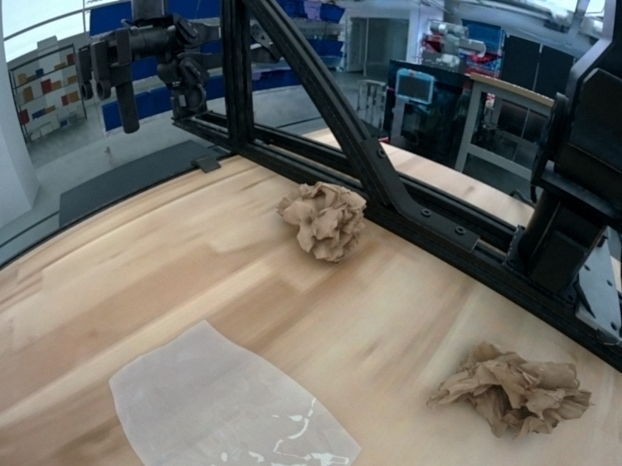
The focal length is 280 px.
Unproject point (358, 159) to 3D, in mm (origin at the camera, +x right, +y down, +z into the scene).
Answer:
(39, -61, 218)

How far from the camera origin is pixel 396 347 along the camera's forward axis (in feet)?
0.459

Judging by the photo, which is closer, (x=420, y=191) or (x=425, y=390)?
(x=425, y=390)

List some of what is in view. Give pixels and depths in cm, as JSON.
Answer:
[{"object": "brown crumpled paper", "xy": [536, 382], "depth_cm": 7.6}]

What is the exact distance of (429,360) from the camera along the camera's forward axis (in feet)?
0.432

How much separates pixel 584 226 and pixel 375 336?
0.146 metres

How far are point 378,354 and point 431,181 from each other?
234mm

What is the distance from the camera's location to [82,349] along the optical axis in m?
0.122

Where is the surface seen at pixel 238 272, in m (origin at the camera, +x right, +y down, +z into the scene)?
(-0.050, 0.027, 0.184)

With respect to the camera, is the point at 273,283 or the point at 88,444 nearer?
the point at 88,444

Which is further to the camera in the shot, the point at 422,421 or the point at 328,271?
the point at 328,271

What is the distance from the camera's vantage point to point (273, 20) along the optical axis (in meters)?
0.198

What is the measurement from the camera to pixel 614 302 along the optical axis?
11.6cm

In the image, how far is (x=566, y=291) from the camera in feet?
0.432

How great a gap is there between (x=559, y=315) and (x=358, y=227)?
0.169 m

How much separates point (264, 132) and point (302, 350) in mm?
323

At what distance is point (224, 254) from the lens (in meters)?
0.198

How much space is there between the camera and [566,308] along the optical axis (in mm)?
126
